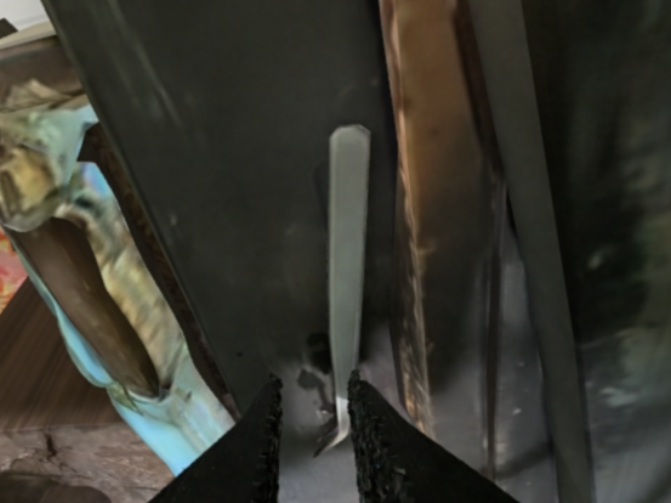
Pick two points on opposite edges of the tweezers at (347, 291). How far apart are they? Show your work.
Physical size ≈ 1.0 cm
Edges: (326, 290), (362, 292)
Size in the image = √((362 − 326)² + (292 − 290)²) = 36 px
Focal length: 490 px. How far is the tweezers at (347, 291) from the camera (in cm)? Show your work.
Distance = focal length × physical size / size in the image = 490 × 1.0 / 36 = 13.6 cm
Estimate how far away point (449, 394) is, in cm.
14.2
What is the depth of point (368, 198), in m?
0.127
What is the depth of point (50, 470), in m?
0.298
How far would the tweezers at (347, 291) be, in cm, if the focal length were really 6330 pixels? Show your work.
Distance = focal length × physical size / size in the image = 6330 × 1.0 / 36 = 175.8 cm
